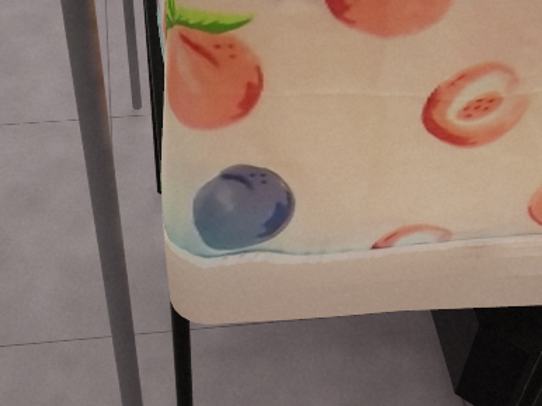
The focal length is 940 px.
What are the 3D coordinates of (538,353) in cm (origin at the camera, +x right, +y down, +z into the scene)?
(41.0, 23.1, 145.2)

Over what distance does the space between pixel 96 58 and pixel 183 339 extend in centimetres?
55.2

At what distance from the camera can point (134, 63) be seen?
2.060 metres

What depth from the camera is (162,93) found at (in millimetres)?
1113

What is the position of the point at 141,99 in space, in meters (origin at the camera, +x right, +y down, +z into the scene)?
(-0.296, -0.237, 2.146)

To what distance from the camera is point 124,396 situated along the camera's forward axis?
3.168 ft

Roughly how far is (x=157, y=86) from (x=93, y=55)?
0.485m

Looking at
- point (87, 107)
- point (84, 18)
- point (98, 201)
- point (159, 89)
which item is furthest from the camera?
point (159, 89)

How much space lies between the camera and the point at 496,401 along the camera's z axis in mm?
1574

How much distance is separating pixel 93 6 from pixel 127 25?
4.608ft

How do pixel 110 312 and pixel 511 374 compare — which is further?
pixel 511 374

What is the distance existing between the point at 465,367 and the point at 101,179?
3.300 ft

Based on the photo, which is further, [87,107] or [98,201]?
[98,201]

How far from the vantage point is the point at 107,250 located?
0.788 m

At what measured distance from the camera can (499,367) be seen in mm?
1516

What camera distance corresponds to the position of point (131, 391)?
0.955 metres

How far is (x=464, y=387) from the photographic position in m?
1.608

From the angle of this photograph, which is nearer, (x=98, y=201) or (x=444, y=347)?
(x=98, y=201)

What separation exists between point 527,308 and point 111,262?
2.956 feet

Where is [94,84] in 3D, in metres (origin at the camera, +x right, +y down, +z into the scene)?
(-0.123, -0.082, 0.657)

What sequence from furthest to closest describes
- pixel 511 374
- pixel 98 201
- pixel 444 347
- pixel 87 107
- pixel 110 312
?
pixel 444 347 → pixel 511 374 → pixel 110 312 → pixel 98 201 → pixel 87 107

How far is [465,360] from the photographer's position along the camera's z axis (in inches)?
61.66

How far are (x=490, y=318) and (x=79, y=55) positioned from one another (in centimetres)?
101.9
